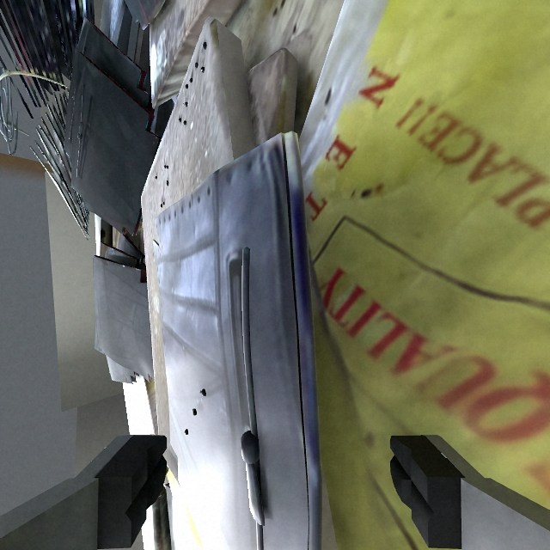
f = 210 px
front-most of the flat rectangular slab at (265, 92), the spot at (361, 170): the spot at (361, 170)
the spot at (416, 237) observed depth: 8.4 centimeters
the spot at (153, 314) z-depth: 27.1 centimeters
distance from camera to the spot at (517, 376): 7.1 centimeters
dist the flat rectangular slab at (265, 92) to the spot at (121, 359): 47.5 centimeters
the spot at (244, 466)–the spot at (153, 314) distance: 24.7 centimeters
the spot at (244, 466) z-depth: 7.3 centimeters
